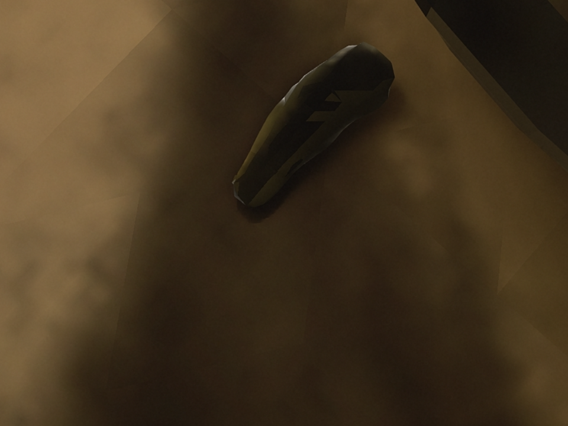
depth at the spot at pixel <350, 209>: 13 cm
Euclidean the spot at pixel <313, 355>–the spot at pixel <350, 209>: 3 cm
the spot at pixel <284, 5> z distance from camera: 13 cm
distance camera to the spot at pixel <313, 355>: 12 cm
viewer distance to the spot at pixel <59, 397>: 12 cm
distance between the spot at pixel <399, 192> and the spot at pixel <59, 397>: 9 cm
